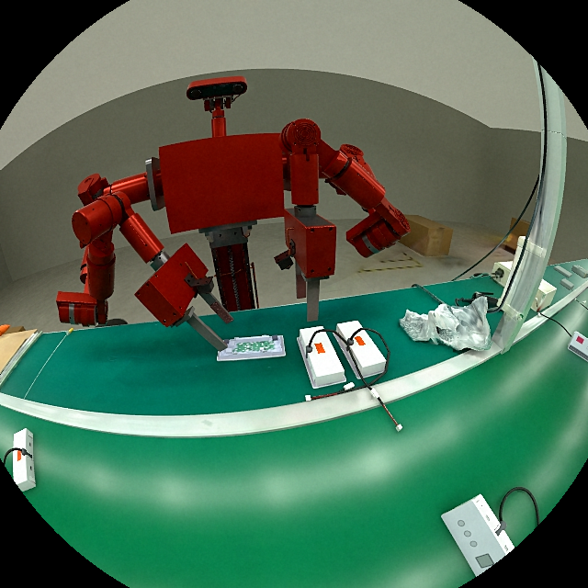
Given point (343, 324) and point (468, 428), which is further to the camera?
point (343, 324)

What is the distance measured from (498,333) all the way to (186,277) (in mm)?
689

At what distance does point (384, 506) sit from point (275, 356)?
330 millimetres

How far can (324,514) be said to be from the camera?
0.19 m

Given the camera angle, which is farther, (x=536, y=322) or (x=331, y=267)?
(x=536, y=322)

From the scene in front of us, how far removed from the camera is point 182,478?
22.7 cm

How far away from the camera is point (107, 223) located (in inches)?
10.05

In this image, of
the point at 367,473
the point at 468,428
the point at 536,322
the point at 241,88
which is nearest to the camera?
the point at 367,473

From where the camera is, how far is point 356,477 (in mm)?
236

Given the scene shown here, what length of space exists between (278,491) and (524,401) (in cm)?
49.2

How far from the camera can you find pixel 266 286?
2.35 meters

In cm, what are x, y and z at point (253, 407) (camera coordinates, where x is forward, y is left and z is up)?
(34.3, 6.7, -18.5)

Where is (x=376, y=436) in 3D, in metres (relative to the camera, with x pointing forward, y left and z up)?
(0.289, -0.124, -0.215)

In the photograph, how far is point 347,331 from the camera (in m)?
0.46

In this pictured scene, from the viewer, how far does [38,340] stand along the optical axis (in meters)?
0.43

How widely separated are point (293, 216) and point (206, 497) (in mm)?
437

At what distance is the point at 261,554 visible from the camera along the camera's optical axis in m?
0.14
